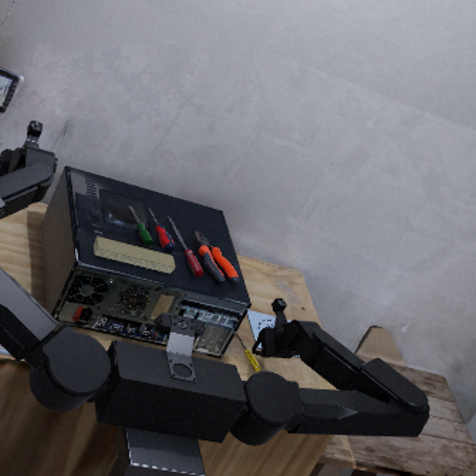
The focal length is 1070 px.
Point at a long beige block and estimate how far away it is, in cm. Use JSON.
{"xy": [118, 249], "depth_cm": 239.9}
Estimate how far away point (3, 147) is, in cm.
266.8
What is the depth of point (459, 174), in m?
3.122
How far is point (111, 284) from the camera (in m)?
2.400
